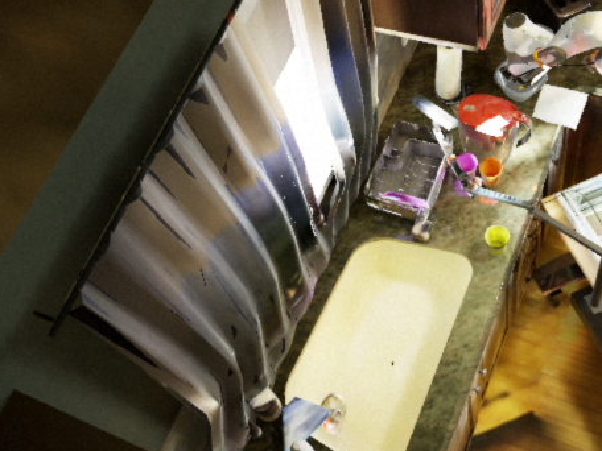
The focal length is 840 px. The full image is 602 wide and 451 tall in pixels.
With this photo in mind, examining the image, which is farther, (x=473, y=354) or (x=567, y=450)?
(x=567, y=450)

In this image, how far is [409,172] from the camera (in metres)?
3.046

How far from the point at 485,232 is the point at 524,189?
0.216 meters

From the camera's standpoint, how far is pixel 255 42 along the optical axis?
2088 millimetres

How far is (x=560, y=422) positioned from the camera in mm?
3478

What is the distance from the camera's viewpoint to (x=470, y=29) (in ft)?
8.475

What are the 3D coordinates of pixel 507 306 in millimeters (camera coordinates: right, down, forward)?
(802, 315, 3317)

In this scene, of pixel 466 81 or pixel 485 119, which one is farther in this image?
pixel 466 81

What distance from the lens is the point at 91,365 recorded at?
1.830 metres

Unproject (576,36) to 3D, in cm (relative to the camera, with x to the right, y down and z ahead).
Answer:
(82.2, -56.7, 255.5)

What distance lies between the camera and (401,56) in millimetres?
3224

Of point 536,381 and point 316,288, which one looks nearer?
point 316,288

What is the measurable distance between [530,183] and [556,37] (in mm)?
556

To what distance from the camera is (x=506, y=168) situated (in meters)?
3.024

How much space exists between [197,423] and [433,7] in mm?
1429

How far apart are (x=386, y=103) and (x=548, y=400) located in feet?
4.627

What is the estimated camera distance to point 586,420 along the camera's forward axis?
11.362ft
